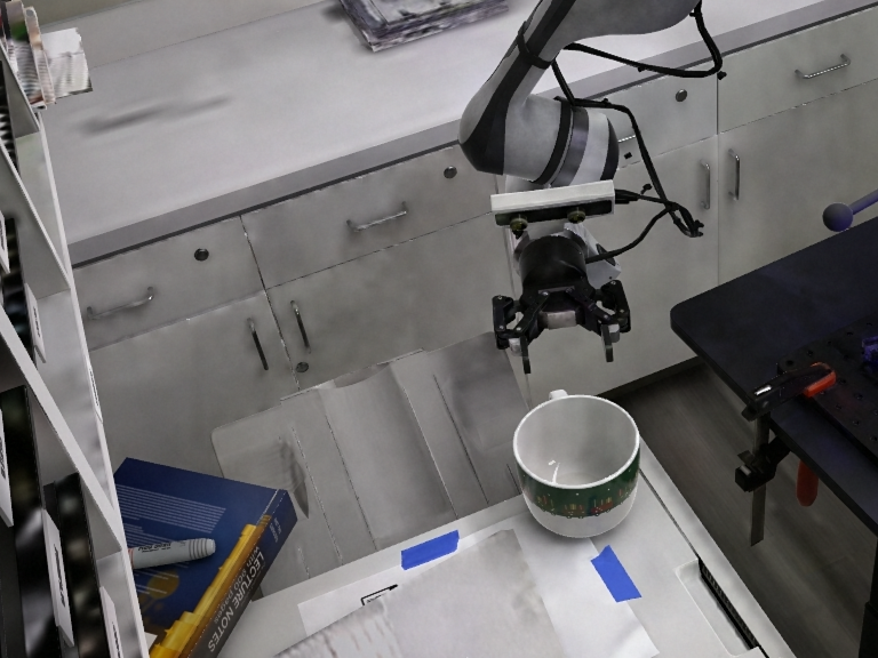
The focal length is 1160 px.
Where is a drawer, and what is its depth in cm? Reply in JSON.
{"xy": [357, 213], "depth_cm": 200.8}
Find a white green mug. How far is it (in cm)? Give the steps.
Location: (588, 460)
Edge pixels: (576, 395), (576, 536)
Apparent span = 536 − 395 = 141 px
Real span ≈ 13.8 cm
Depth = focal length × real span / apparent span = 1160 × 13.8 / 141 = 113.5 cm
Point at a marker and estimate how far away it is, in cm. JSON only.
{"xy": [175, 555], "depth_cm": 108.3}
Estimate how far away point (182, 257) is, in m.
1.92
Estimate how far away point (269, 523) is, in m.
1.12
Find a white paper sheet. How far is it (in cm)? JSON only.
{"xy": [600, 610], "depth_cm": 105.9}
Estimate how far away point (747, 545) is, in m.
2.30
